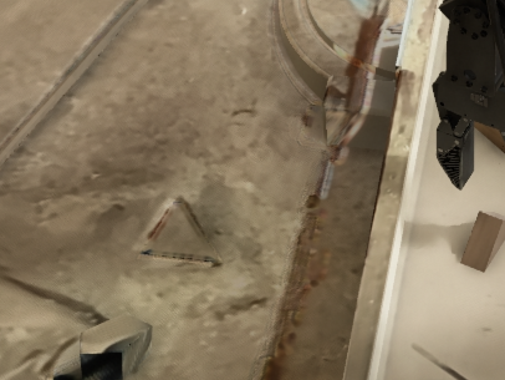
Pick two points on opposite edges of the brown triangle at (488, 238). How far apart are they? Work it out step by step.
Real span ≈ 5.7 cm
Edge pixels: (477, 270), (498, 214)
Span in the image = √((498 − 477)² + (270 − 214)²) = 60 px
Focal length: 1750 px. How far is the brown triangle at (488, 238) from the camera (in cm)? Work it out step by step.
Depth = focal length × real span ÷ span in the image = 1750 × 5.7 ÷ 60 = 166.2 cm
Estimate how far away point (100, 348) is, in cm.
154.3
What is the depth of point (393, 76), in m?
1.766
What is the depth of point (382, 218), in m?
1.517
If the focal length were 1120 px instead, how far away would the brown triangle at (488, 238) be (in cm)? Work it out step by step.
Depth = focal length × real span ÷ span in the image = 1120 × 5.7 ÷ 60 = 106.4 cm
